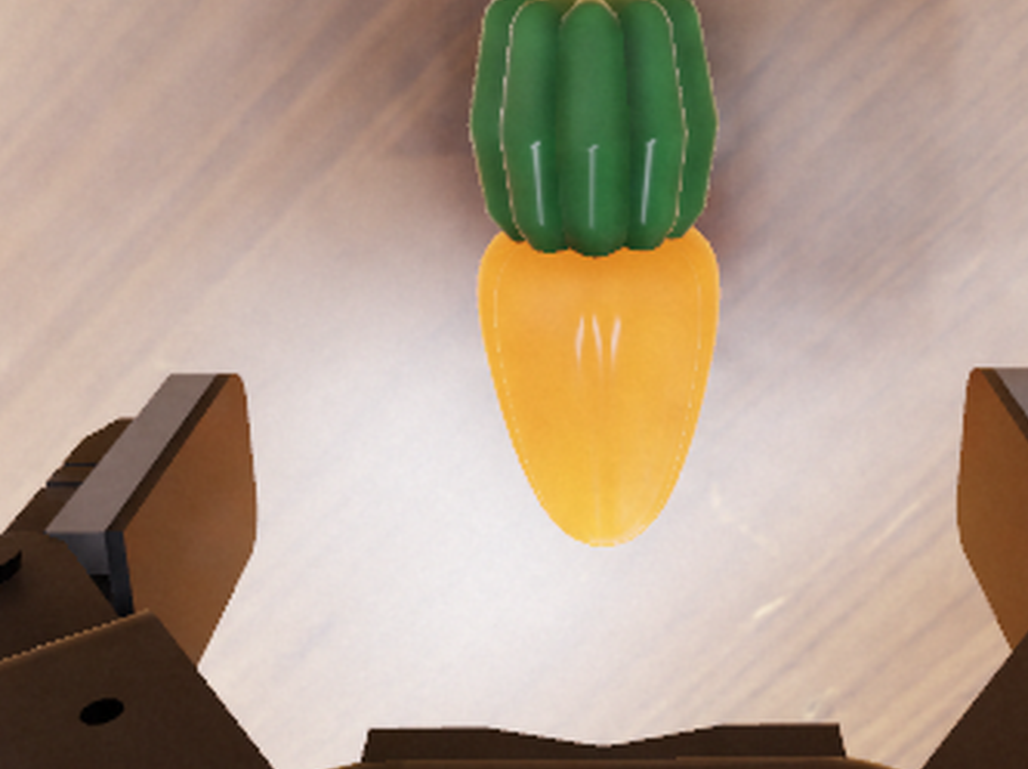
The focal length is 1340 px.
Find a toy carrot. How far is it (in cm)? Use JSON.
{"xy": [606, 121], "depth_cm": 19.0}
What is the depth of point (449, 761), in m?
0.084
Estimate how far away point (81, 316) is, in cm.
23.8
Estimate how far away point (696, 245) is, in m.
0.210
